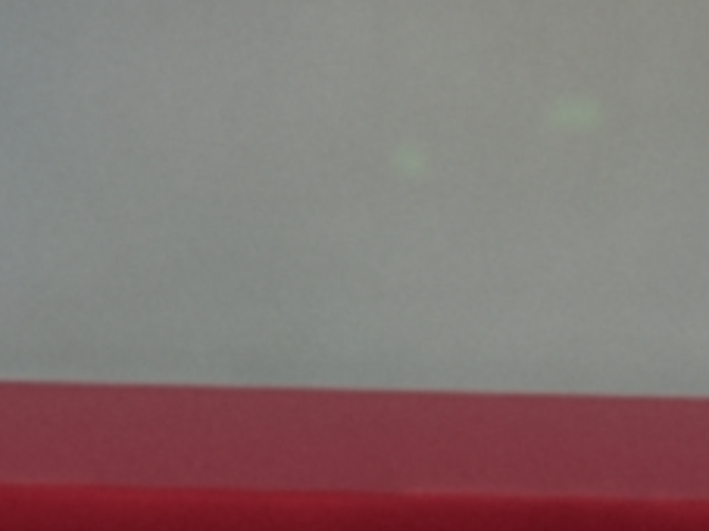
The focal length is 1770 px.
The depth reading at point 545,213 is 14.4 cm.
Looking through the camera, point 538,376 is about 15.0 cm away.
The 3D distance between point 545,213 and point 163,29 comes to 3.4 cm.
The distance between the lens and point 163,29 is 13.7 cm.
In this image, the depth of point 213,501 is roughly 7.8 cm.
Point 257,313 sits 14.8 cm from the camera.
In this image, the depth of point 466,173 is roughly 14.2 cm.
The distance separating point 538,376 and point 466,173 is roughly 2.0 cm.
